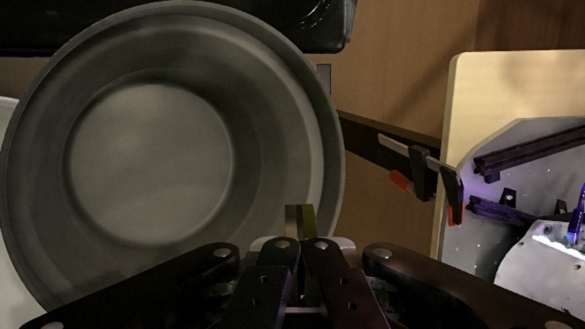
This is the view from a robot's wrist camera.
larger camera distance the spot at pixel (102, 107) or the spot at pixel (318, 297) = The spot at pixel (102, 107)
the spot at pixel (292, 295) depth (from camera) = 0.112 meters
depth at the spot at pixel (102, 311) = 0.095 meters
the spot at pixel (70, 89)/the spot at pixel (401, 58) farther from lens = The spot at pixel (401, 58)
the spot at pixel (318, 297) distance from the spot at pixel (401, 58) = 1.452 meters
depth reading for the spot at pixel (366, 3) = 1.349 meters
